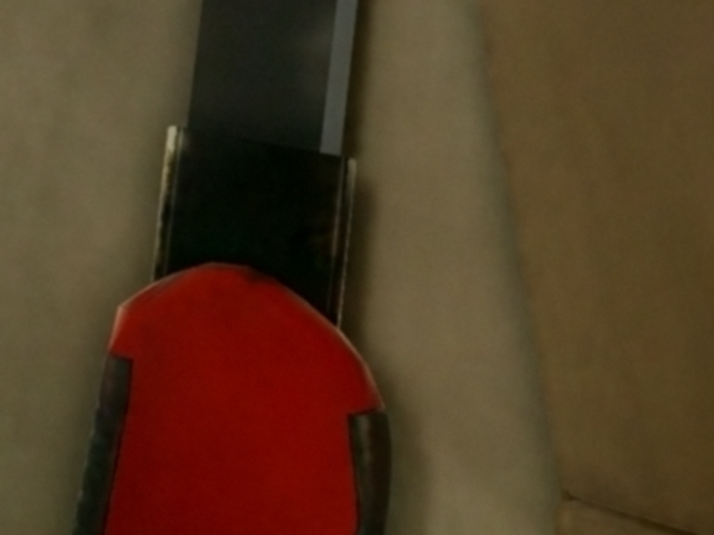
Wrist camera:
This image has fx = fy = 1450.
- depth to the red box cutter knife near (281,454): 14.6cm
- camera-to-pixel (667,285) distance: 11.5cm
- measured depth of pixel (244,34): 16.1cm
